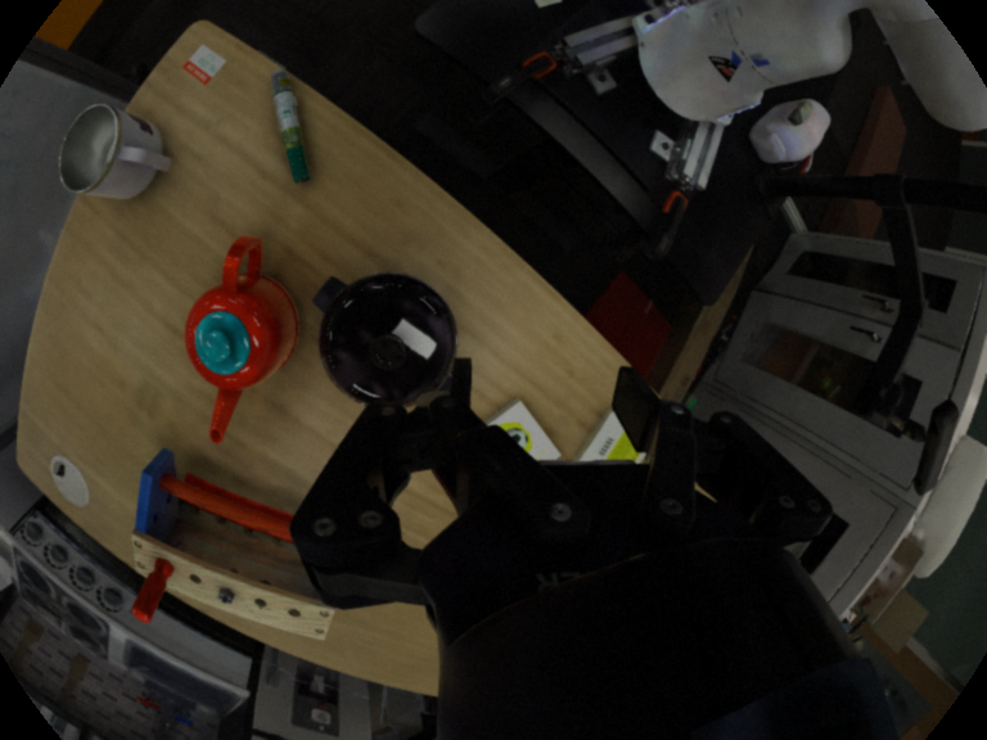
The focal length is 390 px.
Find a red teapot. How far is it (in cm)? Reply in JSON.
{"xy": [271, 324], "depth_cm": 29.9}
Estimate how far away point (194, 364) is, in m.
0.280
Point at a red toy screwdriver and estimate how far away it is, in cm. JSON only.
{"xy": [142, 603], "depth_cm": 22.1}
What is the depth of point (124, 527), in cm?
37.2
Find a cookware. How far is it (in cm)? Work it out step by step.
Position in the image: (364, 356)
Endpoints: (318, 339), (458, 339)
Size in pixels = 458 - 318 = 140 px
True size ≈ 12.6 cm
Distance = focal length × true size / size in pixels = 390 × 12.6 / 140 = 35.1 cm
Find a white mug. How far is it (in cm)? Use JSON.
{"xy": [126, 152], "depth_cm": 20.1}
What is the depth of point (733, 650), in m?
0.027
